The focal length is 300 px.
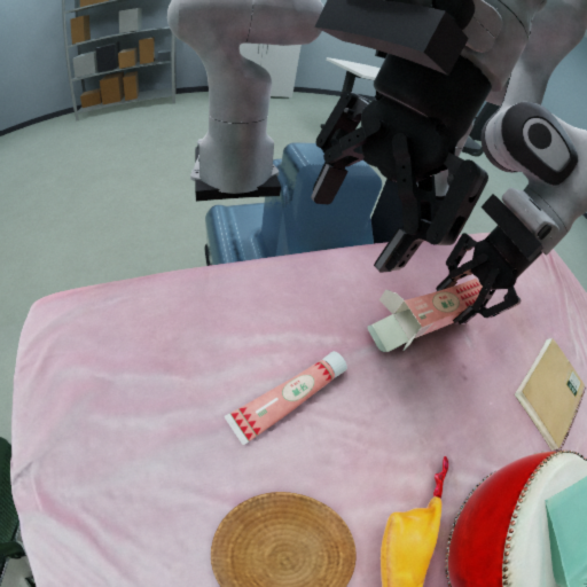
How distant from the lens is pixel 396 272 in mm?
506

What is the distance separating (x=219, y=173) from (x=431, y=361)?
0.49 metres

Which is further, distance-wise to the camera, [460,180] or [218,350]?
[218,350]

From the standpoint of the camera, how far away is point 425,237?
0.597 feet

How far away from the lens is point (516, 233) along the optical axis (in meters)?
0.28

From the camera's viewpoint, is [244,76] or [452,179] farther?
[244,76]

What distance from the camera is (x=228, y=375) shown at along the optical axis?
351 mm

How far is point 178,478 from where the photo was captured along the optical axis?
0.27 metres

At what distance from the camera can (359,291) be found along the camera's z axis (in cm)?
46.5

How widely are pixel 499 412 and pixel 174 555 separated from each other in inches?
18.76

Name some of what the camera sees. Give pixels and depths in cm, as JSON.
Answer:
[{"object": "brown spiral notebook", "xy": [540, 388], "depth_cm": 38.0}, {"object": "toothpaste box", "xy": [384, 333], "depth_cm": 40.6}, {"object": "red drum", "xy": [482, 554], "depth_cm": 17.2}, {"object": "yellow rubber chicken", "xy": [416, 546], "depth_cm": 21.2}]

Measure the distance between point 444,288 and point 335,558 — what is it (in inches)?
15.59

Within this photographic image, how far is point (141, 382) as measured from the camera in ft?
1.06

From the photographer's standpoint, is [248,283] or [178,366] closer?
[178,366]

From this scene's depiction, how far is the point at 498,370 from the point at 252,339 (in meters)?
0.40

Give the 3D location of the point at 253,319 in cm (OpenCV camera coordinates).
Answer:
(-5.4, 3.5, 40.6)

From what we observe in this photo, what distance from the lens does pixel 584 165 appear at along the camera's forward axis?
22.0cm

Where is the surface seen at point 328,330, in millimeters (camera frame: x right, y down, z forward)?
(49, 52, 412)
